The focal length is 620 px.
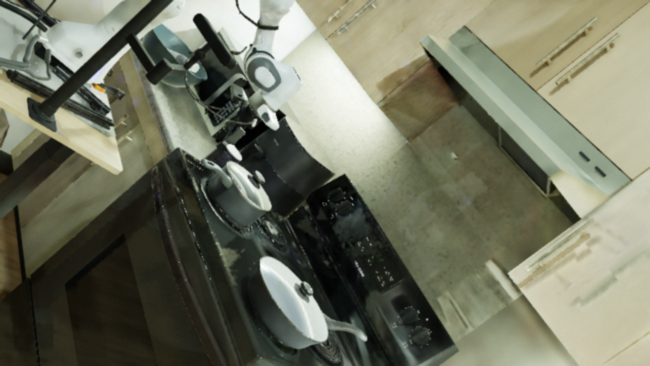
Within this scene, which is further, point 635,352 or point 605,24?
point 605,24

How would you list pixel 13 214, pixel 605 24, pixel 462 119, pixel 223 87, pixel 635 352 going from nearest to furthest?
pixel 635 352 → pixel 605 24 → pixel 462 119 → pixel 223 87 → pixel 13 214

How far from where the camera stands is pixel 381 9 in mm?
2236

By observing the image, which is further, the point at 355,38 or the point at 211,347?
the point at 355,38

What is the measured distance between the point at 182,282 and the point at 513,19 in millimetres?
1256

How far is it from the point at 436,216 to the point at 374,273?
1.005 ft

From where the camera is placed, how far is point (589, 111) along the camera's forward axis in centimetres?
164.8

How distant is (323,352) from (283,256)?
40.4 centimetres

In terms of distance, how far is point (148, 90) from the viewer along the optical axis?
7.306 feet

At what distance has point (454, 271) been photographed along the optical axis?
1.981m

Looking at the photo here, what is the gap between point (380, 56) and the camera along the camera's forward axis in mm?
2139

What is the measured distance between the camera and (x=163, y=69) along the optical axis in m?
1.432

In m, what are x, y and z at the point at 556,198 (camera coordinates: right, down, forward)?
(0.710, 0.048, 1.895)

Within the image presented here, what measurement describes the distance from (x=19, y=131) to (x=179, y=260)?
1.451 meters

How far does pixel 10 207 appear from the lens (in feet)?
6.036

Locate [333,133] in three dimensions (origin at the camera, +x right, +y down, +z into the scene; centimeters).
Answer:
(3.3, -20.2, 251.4)

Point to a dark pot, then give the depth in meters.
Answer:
(219,187), 1.778 meters

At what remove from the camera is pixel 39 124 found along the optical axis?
1.516 m
